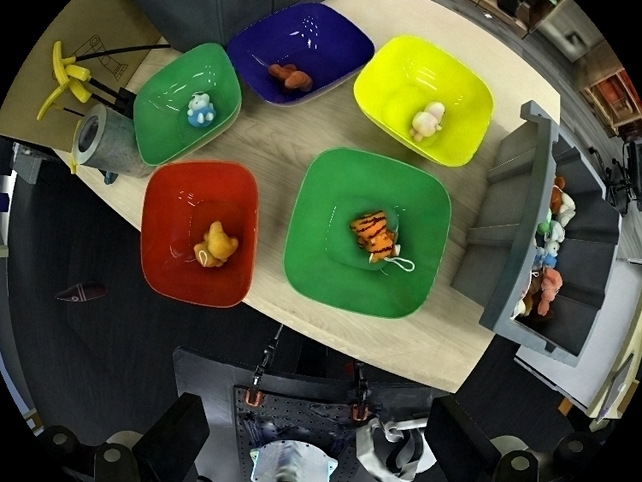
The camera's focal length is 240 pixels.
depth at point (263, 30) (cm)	29
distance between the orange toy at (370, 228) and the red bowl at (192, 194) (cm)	29
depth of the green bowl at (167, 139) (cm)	35
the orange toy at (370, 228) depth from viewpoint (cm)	32
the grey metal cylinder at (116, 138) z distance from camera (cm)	25
